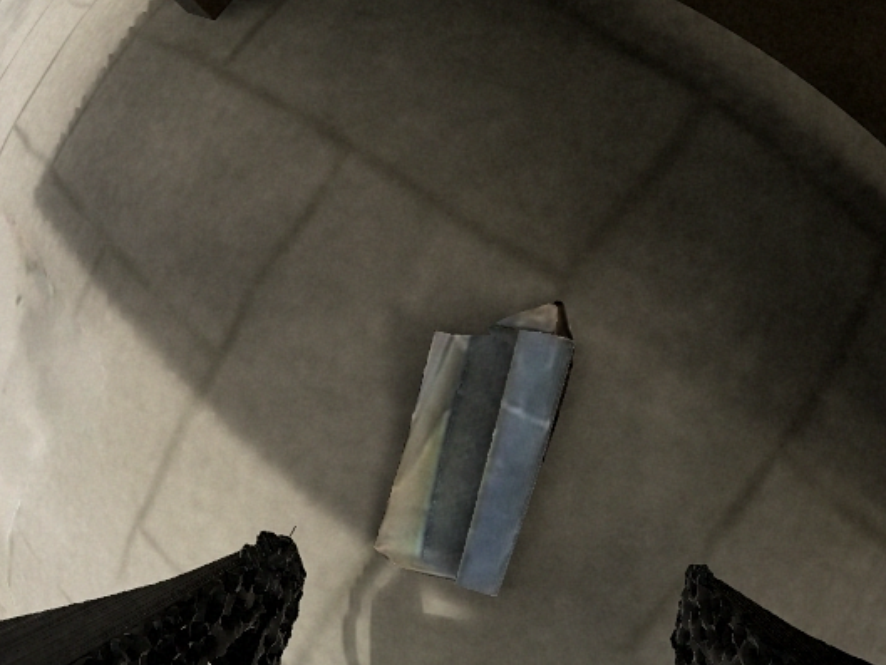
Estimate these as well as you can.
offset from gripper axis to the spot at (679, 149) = right by 2.8 inches, then up by 3.9 inches
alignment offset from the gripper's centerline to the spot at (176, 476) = left by 6.3 inches, then down by 1.6 inches
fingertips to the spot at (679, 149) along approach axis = 5.1 inches
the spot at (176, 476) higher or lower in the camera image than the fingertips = higher
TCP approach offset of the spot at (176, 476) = 3.5 inches
